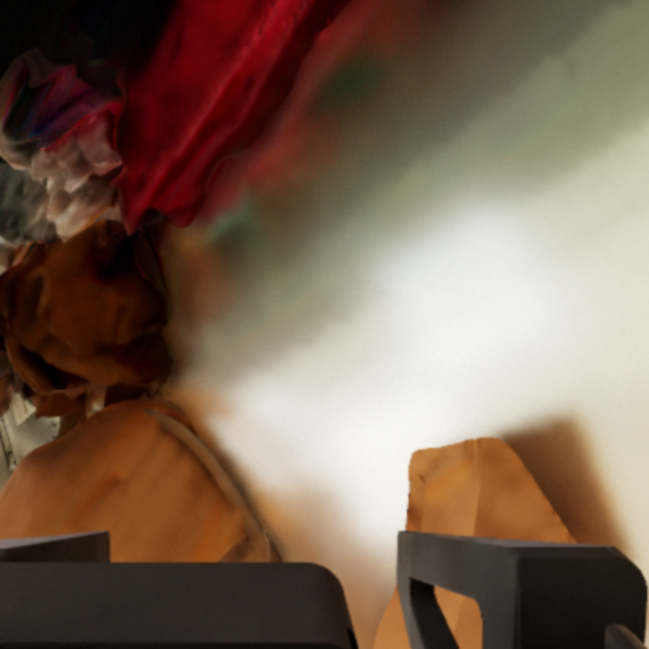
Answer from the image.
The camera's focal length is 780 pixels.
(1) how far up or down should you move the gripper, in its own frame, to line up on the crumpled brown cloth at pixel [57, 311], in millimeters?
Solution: 23 mm up
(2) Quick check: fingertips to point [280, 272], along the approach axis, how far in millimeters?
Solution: 216 mm
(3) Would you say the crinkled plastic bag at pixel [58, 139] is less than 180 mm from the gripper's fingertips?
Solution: no
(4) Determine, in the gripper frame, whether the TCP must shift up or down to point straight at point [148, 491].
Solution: down
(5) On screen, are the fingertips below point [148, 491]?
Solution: yes
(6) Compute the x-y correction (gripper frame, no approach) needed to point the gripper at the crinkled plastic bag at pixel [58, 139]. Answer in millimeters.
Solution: 94 mm left and 121 mm up
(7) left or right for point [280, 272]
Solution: right
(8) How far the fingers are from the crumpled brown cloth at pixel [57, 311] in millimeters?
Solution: 314 mm
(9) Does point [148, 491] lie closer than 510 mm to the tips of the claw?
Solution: yes
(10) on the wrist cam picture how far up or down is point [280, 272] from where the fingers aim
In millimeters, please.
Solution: 53 mm up
